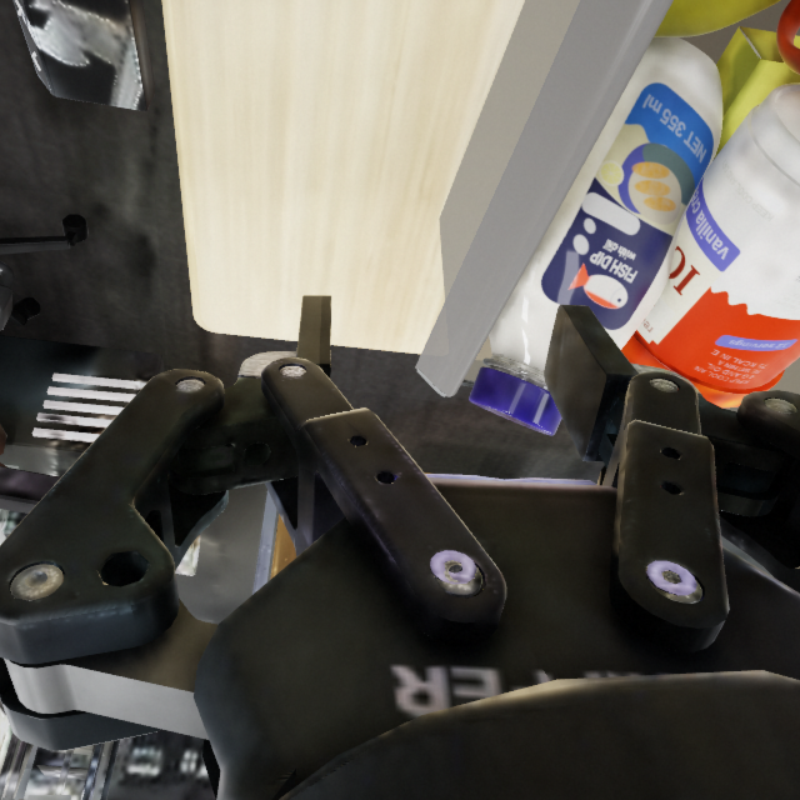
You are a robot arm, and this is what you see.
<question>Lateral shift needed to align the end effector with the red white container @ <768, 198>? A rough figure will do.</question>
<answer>right 14 centimetres</answer>
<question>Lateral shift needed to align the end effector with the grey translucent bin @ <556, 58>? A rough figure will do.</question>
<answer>right 4 centimetres</answer>
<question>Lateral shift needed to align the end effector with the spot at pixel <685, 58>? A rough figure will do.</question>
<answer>right 12 centimetres</answer>
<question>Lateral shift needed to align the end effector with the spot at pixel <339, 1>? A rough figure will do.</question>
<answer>left 3 centimetres</answer>
